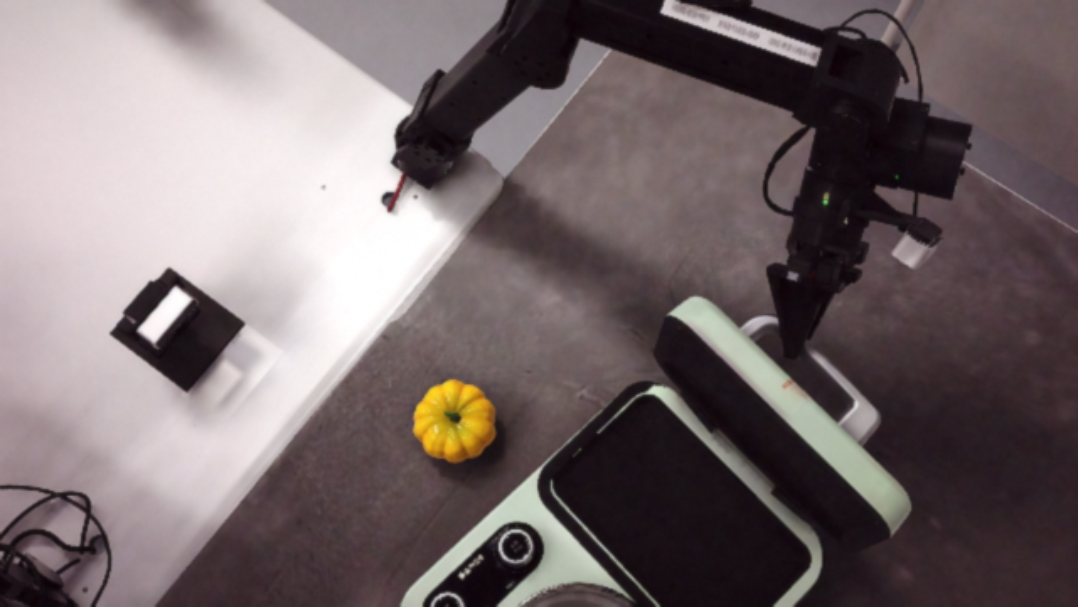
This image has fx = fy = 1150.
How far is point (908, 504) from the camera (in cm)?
92.9
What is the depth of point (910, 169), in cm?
89.9
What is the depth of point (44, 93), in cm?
129.1
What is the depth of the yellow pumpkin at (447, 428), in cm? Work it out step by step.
Real size ≈ 8.0 cm
Endpoints: (426, 450), (483, 393)
Apparent size = √((483 - 426)² + (450 - 393)²) = 81 px
Distance = focal length · real size / apparent size = 1150 · 8.0 / 81 = 113.6 cm
